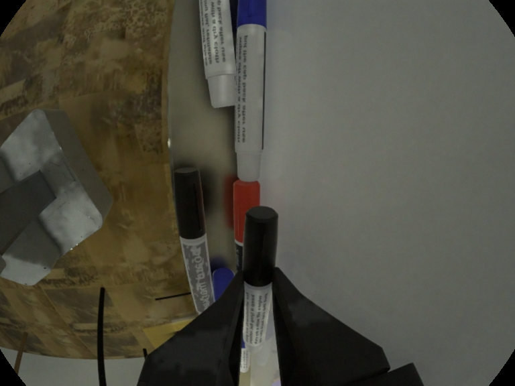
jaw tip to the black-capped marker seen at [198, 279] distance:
5.0cm
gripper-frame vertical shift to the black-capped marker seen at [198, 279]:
2.1cm down
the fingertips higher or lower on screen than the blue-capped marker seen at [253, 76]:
lower
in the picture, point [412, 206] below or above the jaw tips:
above
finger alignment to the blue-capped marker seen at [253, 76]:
0.2cm to the left, 10.7cm up
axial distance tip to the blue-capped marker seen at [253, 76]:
3.4cm
